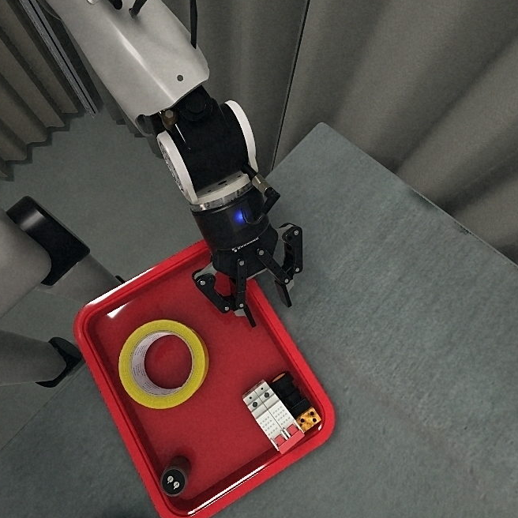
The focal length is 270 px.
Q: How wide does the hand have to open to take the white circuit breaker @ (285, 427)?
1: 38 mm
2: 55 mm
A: 1
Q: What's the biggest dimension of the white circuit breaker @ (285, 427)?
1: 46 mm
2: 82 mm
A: 2
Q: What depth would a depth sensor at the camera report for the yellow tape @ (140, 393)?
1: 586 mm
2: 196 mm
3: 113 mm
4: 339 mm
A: 4
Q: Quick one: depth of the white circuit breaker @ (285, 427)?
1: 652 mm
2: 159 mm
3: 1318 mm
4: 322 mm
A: 4
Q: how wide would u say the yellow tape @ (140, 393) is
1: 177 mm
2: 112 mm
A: 2
